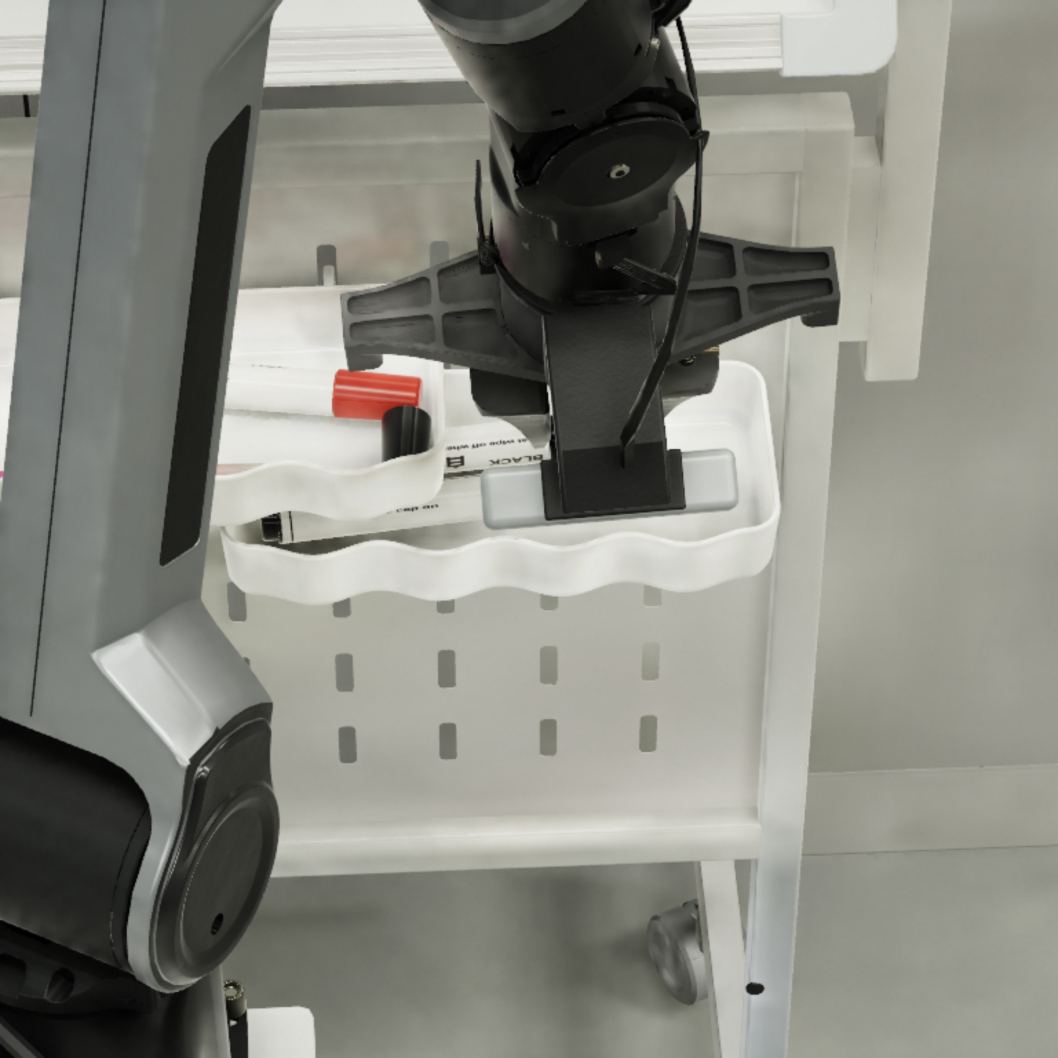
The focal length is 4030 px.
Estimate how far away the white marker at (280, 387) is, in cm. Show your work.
Physical size ≈ 1.6 cm
Endpoints: (278, 411), (282, 366)
Size in pixels = √((282 - 278)² + (411 - 366)²) = 45 px
Depth = focal length · physical size / size in pixels = 4030 · 1.6 / 45 = 143.3 cm
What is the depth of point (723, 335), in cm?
130.5
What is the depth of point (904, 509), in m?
1.957
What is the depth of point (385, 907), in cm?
210.4
